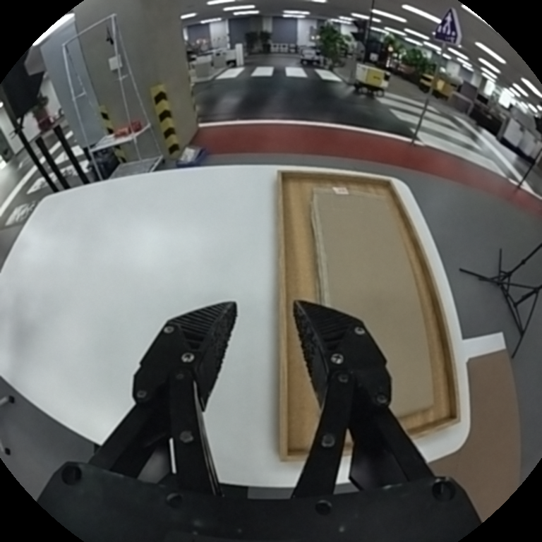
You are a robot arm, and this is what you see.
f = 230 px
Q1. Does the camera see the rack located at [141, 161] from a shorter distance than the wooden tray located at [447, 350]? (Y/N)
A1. N

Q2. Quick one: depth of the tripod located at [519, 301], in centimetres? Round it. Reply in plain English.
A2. In this image, the depth of the tripod located at [519, 301] is roughly 92 centimetres.

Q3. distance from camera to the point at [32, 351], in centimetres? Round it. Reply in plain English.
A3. In camera coordinates, the point at [32, 351] has a depth of 25 centimetres.

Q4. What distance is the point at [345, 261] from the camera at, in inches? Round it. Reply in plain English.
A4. The point at [345, 261] appears at a camera distance of 13 inches.

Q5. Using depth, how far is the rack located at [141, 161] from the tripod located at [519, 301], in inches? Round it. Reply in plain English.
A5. Taking depth into account, the rack located at [141, 161] and the tripod located at [519, 301] are 125 inches apart.

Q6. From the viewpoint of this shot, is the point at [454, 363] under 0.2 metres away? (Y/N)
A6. N

